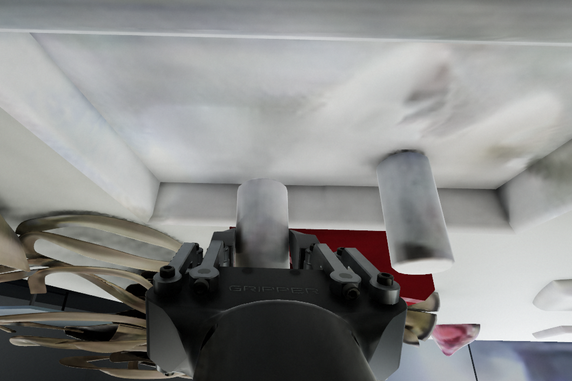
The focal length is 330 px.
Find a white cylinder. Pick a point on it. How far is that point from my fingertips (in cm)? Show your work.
Where the fingertips would meet: at (261, 231), depth ≈ 23.5 cm
White cylinder: at (416, 247), depth ≈ 20.2 cm
Forward = object depth - fingertip depth = 20.2 - 23.5 = -3.3 cm
Right of the fingertips ≈ 9.1 cm
Down from the fingertips ≈ 0.6 cm
Total distance = sqrt(forward^2 + right^2 + down^2) = sqrt((-3.3)^2 + 9.1^2 + 0.6^2) = 9.7 cm
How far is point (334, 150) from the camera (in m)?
0.237
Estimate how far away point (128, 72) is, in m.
0.179
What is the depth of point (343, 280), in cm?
11.8
